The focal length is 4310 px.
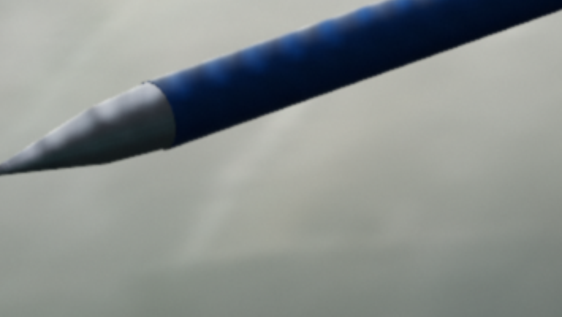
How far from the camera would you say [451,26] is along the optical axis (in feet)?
1.69

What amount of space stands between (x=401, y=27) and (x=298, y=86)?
1.6 centimetres

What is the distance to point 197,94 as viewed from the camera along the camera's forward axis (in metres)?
0.50

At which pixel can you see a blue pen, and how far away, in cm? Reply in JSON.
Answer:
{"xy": [448, 3], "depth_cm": 51.7}

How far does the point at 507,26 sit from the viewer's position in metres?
0.52

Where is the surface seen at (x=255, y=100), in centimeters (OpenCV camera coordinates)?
(-0.3, -0.7, 50.2)

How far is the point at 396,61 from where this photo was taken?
1.685 ft

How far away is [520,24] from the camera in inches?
20.67

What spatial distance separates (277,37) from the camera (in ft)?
1.67

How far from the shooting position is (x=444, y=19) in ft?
1.69

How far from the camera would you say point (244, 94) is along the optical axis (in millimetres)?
501

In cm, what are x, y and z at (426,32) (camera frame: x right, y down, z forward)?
(1.7, -1.5, 51.4)
